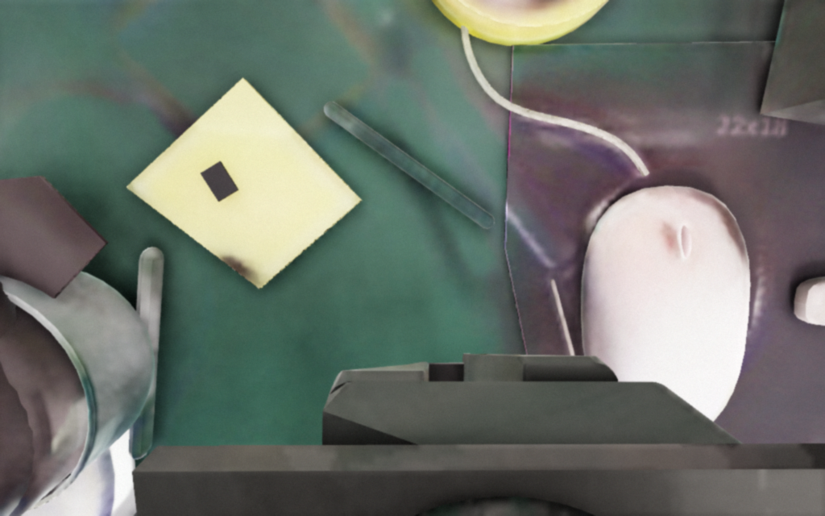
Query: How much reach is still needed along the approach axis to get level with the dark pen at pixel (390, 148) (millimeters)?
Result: 35
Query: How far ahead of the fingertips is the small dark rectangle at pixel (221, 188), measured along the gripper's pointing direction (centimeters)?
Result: 3.6
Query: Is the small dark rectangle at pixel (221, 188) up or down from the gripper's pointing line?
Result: up
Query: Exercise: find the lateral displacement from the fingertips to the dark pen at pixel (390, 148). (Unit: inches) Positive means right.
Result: -0.9
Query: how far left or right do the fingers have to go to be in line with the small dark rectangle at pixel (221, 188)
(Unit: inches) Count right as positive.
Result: -3.9
